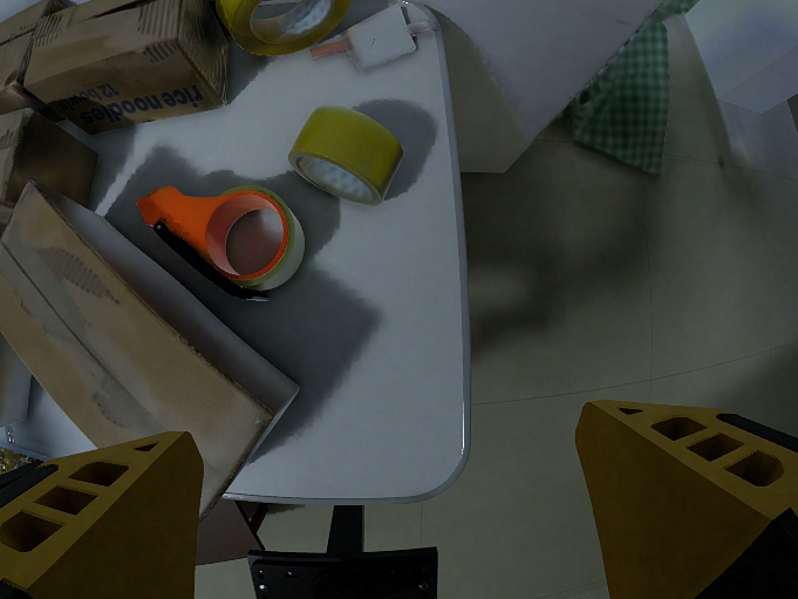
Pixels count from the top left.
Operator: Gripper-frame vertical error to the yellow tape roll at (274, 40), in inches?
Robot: 5.9 inches up
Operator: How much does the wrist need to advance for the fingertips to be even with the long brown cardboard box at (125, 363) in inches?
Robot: Around 5.8 inches
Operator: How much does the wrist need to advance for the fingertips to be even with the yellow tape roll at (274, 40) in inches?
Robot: Around 15.2 inches
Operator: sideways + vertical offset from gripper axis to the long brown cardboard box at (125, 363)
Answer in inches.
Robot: 7.1 inches to the left; 3.7 inches down
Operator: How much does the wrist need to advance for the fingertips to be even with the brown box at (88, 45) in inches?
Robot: Around 11.0 inches
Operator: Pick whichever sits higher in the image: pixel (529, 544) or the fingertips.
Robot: The fingertips
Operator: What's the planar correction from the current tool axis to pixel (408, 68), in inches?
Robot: 2.0 inches to the right; 4.6 inches up
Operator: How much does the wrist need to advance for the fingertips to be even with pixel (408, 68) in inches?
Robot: Around 15.8 inches
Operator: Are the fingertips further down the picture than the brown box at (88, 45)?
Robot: Yes
